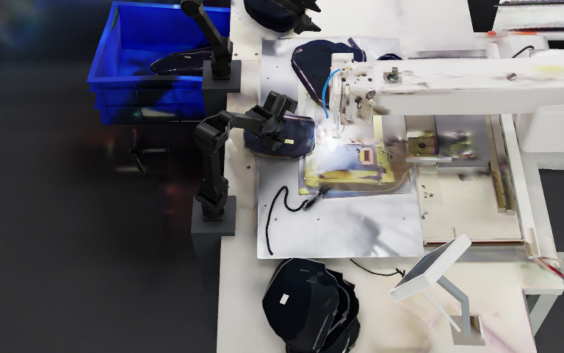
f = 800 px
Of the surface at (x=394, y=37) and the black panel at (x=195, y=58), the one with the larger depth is the black panel at (x=195, y=58).
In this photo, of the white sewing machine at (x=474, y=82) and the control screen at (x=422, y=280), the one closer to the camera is the control screen.
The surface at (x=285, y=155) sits 2.68 m from the camera.
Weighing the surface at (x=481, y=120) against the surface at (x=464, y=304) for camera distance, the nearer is the surface at (x=464, y=304).
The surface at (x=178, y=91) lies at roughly 3.23 m from the camera.
